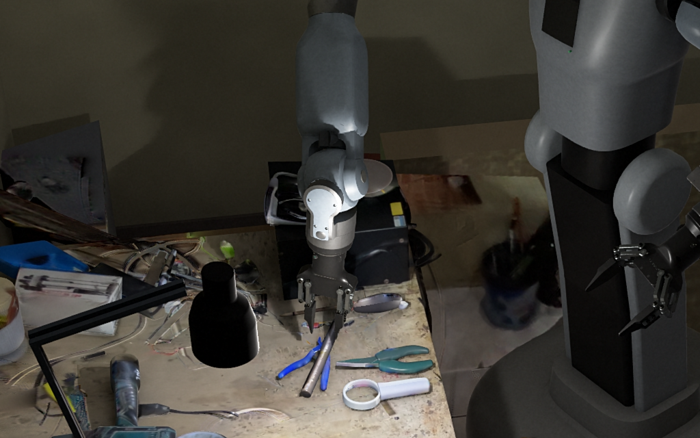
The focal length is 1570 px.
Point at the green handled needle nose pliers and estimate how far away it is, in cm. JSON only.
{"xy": [390, 356], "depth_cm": 252.9}
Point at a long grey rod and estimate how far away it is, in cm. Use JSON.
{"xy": [330, 334], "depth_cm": 255.7}
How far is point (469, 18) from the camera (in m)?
3.590
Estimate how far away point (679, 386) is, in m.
2.852
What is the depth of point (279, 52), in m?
3.585
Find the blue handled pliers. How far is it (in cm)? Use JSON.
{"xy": [303, 362], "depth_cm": 253.2}
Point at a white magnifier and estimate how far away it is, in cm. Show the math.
Pixel: (365, 400)
Opposite edges: (342, 395), (424, 393)
Size in the image = sqrt((424 - 342)^2 + (395 - 393)^2) = 82 px
Real size: about 12.9 cm
Depth = focal length * real size / size in the image = 1570 * 12.9 / 82 = 247.0 cm
